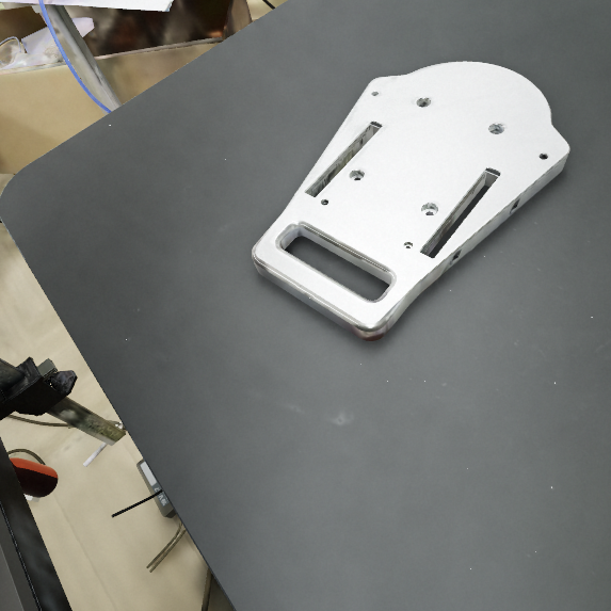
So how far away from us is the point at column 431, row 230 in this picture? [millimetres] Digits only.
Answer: 374
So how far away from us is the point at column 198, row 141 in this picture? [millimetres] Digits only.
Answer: 499
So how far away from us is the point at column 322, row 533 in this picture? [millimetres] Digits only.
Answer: 304
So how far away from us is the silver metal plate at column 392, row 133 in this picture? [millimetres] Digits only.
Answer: 430
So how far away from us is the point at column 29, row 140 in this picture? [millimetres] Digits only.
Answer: 1286
